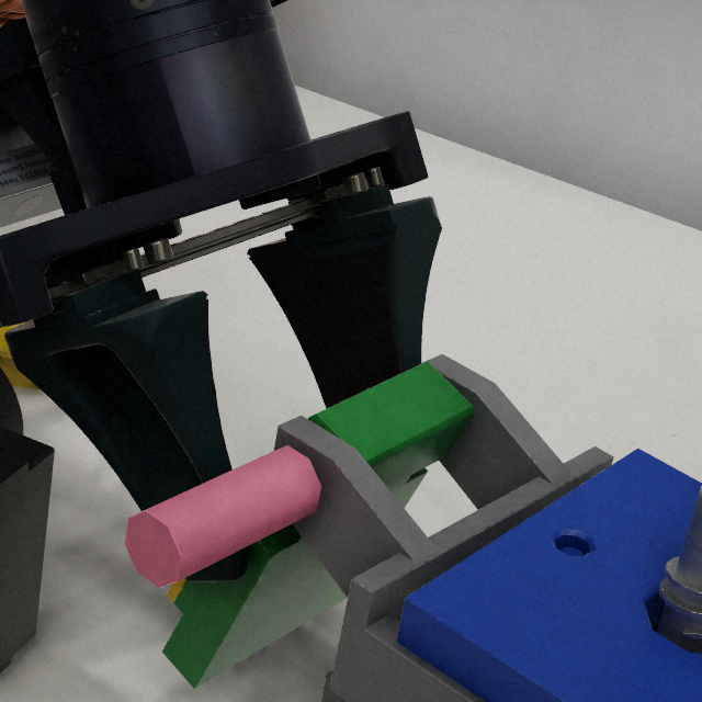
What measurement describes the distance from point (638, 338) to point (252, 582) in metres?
0.313

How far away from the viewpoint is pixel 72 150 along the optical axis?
43.4cm

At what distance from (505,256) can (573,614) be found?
38.5 cm

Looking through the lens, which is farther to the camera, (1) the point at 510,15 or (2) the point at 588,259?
(1) the point at 510,15

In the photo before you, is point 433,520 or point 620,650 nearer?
point 620,650

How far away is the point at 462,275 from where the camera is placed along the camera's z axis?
0.729m

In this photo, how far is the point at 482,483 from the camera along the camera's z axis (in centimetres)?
44.5

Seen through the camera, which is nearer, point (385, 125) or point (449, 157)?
point (385, 125)

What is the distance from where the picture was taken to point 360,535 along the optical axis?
1.321 feet

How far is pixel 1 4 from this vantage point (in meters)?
0.674

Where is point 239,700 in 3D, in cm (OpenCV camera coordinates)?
(-2.9, 9.2, 48.2)

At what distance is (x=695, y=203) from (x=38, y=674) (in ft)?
1.410

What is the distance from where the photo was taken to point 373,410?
0.423m

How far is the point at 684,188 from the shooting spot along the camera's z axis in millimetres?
807

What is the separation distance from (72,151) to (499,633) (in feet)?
0.510

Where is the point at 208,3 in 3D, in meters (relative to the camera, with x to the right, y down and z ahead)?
(-0.032, -0.079, 0.418)

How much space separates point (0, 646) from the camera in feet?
1.532
